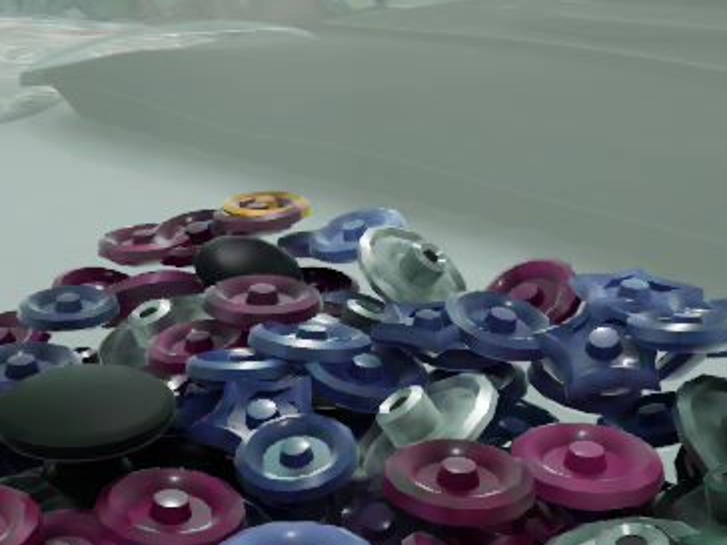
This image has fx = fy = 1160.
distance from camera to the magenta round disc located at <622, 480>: 10.2 cm
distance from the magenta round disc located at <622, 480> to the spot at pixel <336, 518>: 2.6 cm
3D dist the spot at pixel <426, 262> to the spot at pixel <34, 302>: 4.8 cm
